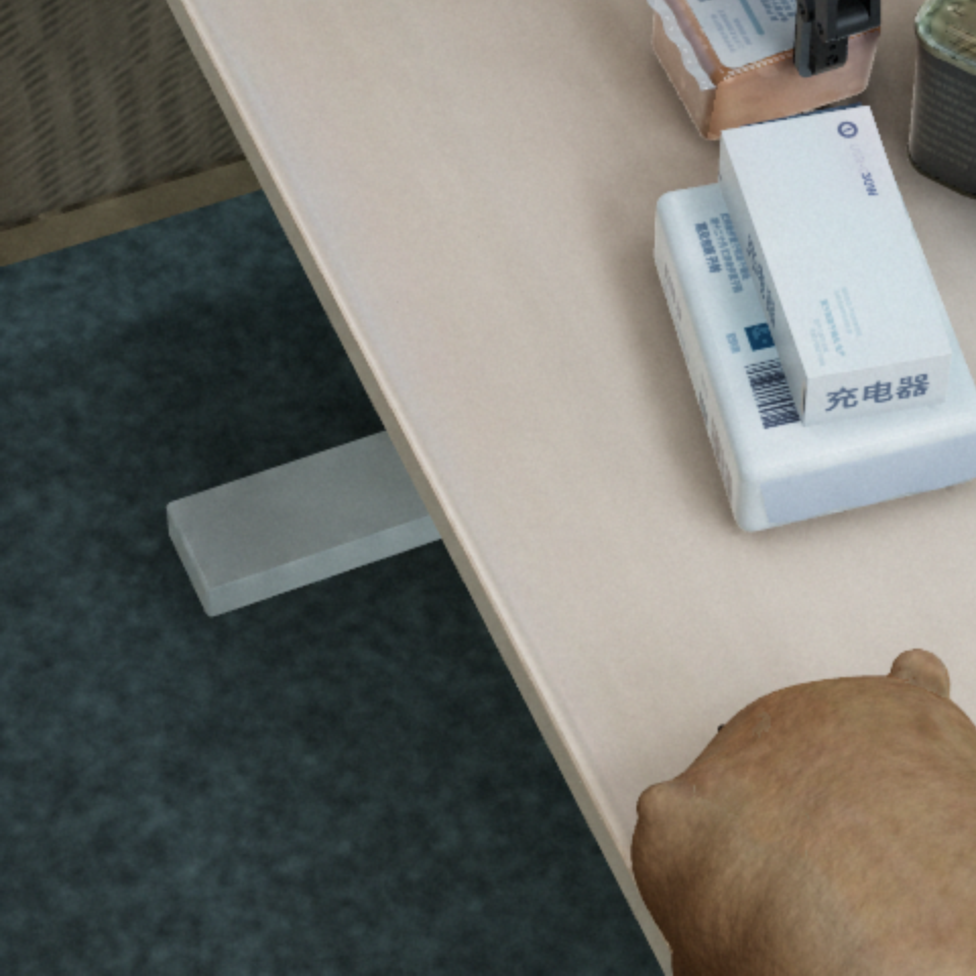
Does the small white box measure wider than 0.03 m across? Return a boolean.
true
